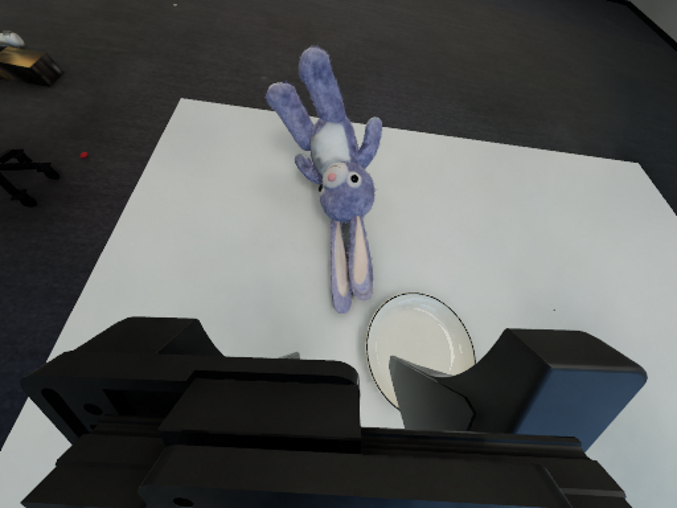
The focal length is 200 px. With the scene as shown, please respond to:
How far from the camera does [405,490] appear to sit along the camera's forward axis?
0.071ft

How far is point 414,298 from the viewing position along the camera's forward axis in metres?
0.351

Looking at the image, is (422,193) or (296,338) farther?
(422,193)

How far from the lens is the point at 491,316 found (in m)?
0.383

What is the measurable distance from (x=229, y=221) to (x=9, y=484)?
1.339 feet

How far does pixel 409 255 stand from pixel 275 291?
275mm

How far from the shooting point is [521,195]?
1.706ft

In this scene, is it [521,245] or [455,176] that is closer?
[521,245]

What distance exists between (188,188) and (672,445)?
1004 millimetres

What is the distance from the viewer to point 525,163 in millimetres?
571

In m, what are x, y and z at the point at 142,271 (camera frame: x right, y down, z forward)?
(-0.335, 0.030, 0.334)

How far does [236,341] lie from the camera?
1.027ft

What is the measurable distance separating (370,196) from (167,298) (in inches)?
15.27

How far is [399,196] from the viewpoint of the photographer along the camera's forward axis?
0.466 meters

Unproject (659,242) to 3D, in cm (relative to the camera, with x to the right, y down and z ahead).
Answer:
(85.1, -3.0, 51.9)

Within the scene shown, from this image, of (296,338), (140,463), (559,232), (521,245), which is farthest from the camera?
(559,232)

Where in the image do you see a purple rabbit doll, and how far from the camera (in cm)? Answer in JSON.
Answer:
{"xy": [348, 169], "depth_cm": 34.2}

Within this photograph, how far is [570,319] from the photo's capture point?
1.321 ft
